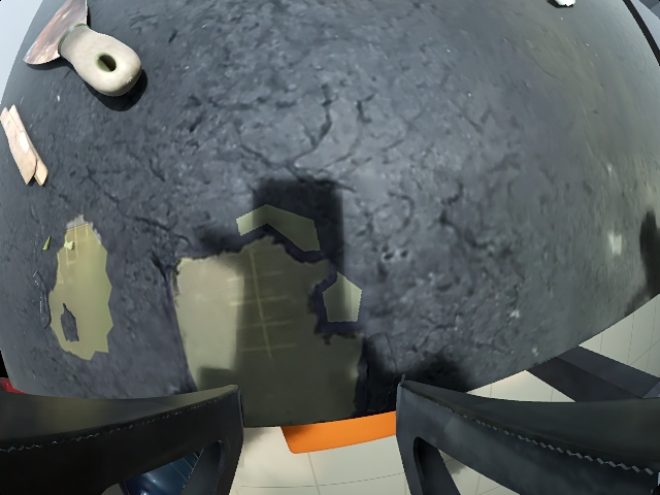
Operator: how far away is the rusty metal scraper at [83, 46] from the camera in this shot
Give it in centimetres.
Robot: Depth: 8.5 cm.
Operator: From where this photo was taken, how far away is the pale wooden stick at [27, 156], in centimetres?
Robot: Roughly 10.2 cm.
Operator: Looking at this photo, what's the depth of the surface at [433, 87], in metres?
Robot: Somewhere near 0.110 m.
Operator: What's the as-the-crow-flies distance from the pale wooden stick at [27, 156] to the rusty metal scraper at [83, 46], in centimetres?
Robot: Close to 8.2 cm.
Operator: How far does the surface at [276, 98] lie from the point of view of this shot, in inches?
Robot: About 4.3 in from the camera.
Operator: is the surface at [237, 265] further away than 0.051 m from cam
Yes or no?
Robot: Yes.
